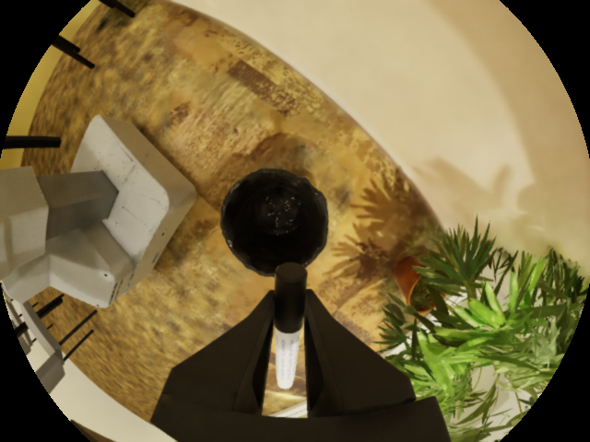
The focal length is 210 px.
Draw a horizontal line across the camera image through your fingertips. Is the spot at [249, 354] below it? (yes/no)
Yes
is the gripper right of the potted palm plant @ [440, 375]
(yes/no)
No
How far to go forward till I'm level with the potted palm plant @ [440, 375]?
Approx. 1.5 centimeters
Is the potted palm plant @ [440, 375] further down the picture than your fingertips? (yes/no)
Yes
